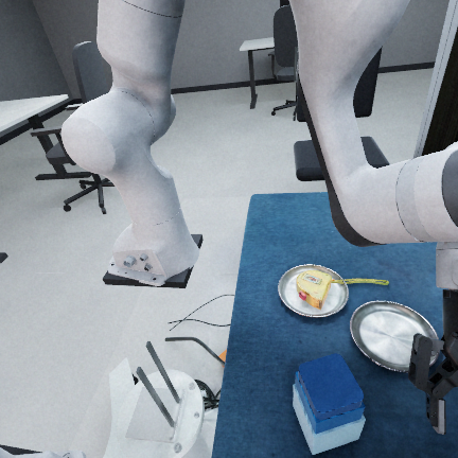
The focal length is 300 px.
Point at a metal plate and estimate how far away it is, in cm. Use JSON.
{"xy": [334, 296], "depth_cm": 60.2}
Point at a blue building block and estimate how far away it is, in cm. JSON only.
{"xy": [330, 394], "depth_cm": 34.6}
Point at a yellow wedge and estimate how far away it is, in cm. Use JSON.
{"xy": [310, 281], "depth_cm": 59.6}
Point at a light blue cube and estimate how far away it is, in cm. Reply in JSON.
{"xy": [349, 435], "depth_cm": 38.8}
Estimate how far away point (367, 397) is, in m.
0.451
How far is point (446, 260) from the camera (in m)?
0.349
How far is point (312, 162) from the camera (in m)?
1.477
